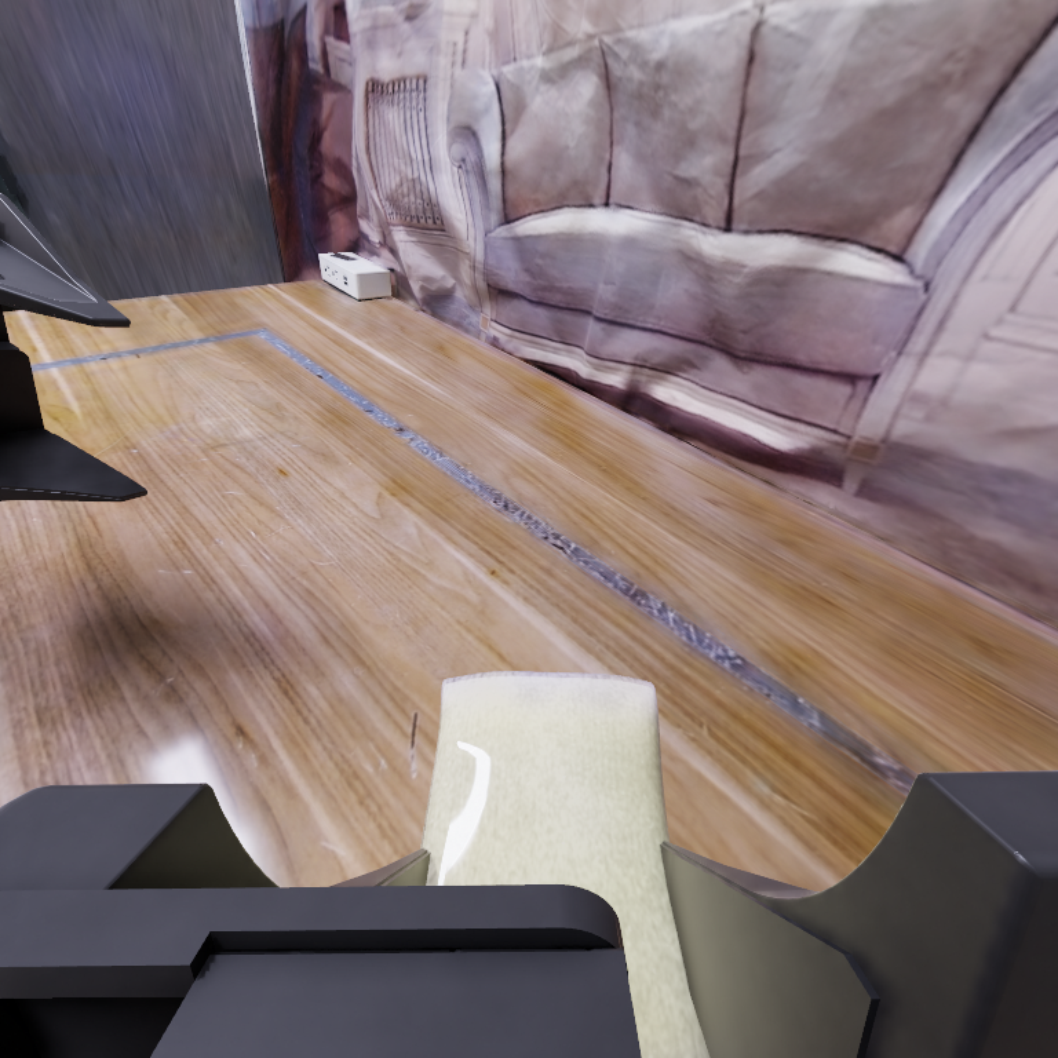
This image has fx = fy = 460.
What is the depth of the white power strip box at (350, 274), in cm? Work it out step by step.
True span ≈ 15.2 cm
Edge pixels: (319, 259), (391, 294)
Span in pixels = √((391 − 319)² + (294 − 259)²) = 80 px
Depth = focal length × true span ÷ span in pixels = 460 × 15.2 ÷ 80 = 87.4 cm
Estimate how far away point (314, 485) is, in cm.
43.9
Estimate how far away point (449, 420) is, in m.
0.557
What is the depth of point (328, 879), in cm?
22.2
